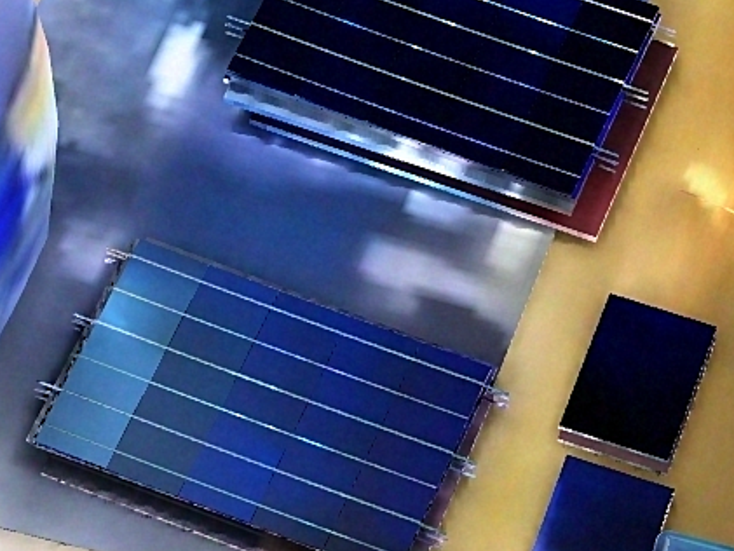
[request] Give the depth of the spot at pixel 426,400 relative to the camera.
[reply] 1.81 m.
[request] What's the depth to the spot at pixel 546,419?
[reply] 1.82 m.
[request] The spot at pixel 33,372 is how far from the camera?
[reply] 1.82 m.
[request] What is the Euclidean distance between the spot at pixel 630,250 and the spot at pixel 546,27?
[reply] 0.11 m.
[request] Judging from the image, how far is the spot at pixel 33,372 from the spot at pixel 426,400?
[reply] 0.16 m.
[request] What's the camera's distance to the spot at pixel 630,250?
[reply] 1.87 m.
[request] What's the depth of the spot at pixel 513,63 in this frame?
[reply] 1.89 m.
